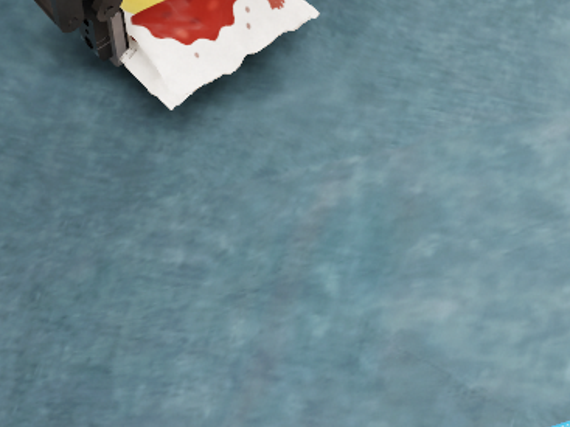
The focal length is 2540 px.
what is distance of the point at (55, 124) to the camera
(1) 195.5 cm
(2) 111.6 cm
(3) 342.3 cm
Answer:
2
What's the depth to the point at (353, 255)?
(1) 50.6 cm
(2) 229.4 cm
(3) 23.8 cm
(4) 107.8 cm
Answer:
4
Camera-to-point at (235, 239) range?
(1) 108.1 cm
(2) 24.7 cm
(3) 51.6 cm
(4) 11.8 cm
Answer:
1
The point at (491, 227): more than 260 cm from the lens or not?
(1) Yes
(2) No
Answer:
2
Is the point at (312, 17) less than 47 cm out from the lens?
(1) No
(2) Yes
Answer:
1
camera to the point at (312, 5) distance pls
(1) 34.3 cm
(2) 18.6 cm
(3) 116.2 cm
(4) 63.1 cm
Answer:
3
